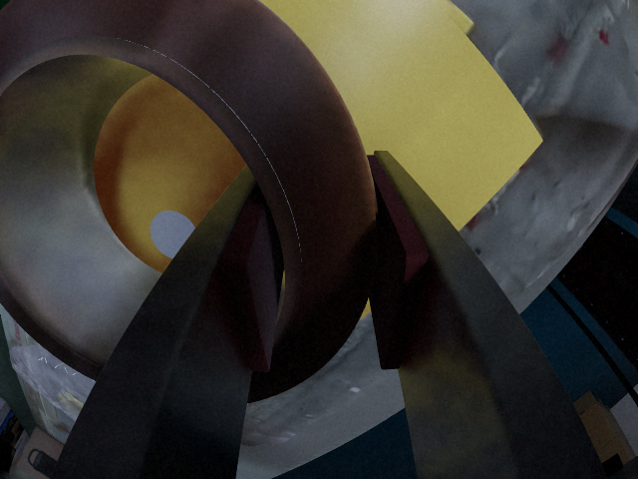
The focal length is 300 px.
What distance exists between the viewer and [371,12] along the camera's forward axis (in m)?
0.088

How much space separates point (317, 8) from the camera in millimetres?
88

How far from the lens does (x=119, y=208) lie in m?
0.122

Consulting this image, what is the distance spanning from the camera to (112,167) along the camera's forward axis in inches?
4.45

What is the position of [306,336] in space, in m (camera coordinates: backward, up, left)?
(-0.060, -0.020, 0.003)

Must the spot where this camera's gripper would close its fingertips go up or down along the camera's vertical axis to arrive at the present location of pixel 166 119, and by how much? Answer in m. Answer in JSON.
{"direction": "up", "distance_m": 0.038}

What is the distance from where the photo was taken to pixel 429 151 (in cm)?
11.3

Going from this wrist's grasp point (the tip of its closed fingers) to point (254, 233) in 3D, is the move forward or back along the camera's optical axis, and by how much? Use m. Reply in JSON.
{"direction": "back", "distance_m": 0.036}

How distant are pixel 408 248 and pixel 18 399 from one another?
2.179ft

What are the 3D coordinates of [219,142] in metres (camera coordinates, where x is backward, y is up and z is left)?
(-0.111, 0.038, 0.039)

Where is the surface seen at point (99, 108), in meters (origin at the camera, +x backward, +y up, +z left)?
(-0.072, 0.041, 0.069)

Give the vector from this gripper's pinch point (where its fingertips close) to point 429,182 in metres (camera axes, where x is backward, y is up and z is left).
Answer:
(-0.044, 0.014, -0.045)

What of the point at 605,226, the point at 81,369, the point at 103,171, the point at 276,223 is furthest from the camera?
the point at 605,226

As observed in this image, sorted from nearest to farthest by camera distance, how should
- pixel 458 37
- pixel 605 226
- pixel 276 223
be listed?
pixel 276 223, pixel 458 37, pixel 605 226

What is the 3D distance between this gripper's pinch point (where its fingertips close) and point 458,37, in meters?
0.087

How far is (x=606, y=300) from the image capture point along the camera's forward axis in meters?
0.315

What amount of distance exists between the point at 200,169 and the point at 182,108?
2.6cm

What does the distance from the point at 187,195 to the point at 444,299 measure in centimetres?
11.7

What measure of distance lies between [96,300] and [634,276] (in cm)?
59.1

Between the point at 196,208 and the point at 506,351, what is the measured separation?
125mm

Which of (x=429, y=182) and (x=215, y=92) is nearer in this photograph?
(x=215, y=92)

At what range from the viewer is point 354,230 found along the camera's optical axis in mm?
48

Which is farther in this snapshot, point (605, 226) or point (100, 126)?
point (605, 226)

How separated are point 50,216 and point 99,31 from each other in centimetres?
6.9

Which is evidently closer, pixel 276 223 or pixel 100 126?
pixel 276 223

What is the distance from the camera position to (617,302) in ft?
0.968

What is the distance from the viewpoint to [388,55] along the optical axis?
9.6 cm
